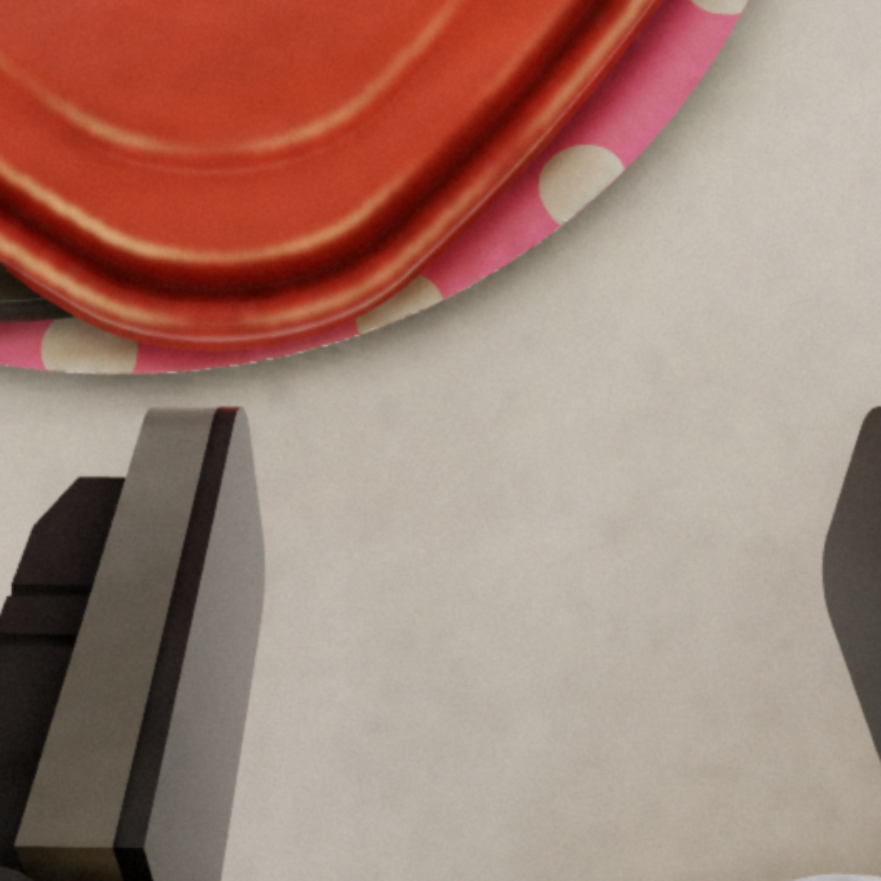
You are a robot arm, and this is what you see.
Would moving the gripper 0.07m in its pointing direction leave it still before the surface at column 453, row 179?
Yes.
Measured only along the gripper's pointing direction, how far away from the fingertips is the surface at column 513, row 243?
Around 3.8in.
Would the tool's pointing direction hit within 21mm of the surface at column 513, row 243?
No.
